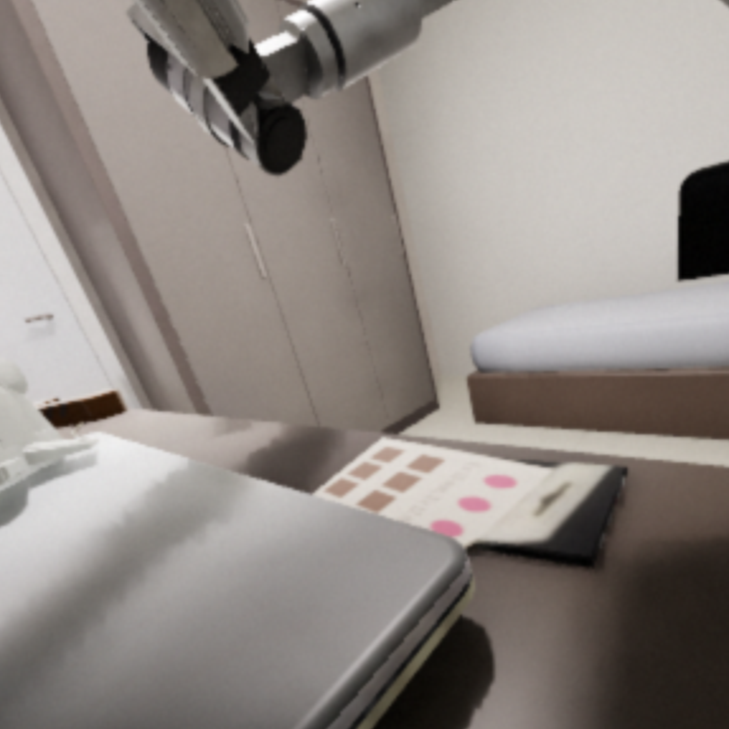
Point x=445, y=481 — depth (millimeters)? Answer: Looks like 155 millimetres.
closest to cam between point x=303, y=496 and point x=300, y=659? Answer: Point x=300, y=659 is the nearer one.
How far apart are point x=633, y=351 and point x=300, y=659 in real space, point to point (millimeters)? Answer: My estimate is 1950 millimetres.
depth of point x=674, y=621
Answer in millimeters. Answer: Around 69 millimetres.
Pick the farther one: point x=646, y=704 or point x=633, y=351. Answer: Point x=633, y=351 is further away.
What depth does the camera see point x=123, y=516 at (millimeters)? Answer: 162 millimetres, roughly.
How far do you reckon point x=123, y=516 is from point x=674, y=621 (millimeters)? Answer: It's about 181 millimetres.
